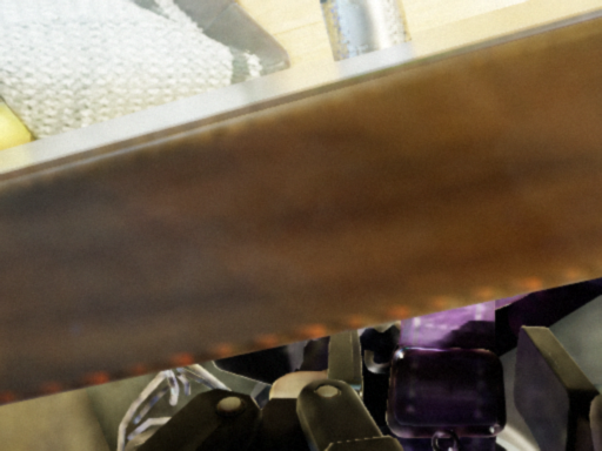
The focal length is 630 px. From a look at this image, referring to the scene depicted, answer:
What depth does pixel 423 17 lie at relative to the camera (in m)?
0.946

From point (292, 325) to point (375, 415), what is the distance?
7.24 inches

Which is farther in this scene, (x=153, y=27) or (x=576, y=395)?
(x=153, y=27)

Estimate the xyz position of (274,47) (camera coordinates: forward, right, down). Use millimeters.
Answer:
(932, -39, -264)

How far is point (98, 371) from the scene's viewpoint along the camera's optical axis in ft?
0.139

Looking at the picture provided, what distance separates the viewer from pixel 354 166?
37 mm

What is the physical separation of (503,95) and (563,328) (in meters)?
0.161

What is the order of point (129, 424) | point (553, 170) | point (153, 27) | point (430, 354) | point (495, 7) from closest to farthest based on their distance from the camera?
1. point (553, 170)
2. point (430, 354)
3. point (129, 424)
4. point (153, 27)
5. point (495, 7)

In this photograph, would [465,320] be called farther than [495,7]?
No

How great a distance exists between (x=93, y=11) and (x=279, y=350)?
75.4cm

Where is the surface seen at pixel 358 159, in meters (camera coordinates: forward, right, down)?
(0.037, 0.003, -0.004)

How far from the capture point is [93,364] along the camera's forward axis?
0.139ft

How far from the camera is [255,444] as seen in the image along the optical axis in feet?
0.370

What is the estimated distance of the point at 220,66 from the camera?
0.892 m

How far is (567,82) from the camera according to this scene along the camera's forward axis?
0.115ft

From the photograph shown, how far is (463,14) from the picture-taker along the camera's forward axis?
0.941 meters

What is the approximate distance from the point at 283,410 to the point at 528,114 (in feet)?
0.326
